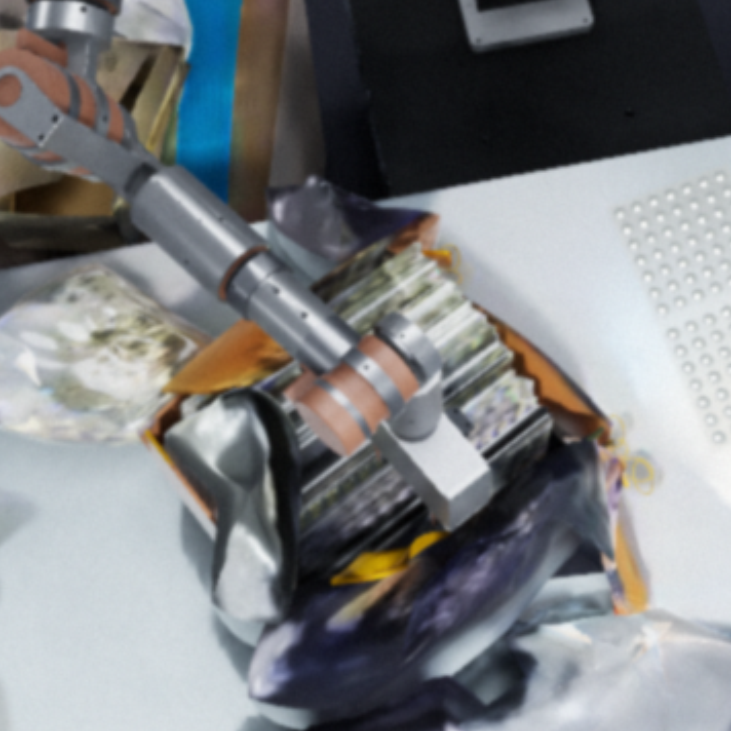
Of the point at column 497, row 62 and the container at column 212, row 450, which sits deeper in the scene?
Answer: point at column 497, row 62
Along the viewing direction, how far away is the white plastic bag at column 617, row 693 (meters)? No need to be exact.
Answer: 1.4
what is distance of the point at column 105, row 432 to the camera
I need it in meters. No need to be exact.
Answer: 1.5
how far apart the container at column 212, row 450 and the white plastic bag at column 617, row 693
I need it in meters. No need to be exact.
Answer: 0.4
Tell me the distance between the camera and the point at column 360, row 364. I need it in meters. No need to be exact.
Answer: 1.1
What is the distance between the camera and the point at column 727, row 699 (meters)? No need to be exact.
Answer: 1.4
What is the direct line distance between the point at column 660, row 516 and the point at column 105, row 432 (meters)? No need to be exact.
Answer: 0.5
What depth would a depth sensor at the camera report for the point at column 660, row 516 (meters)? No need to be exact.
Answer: 1.5
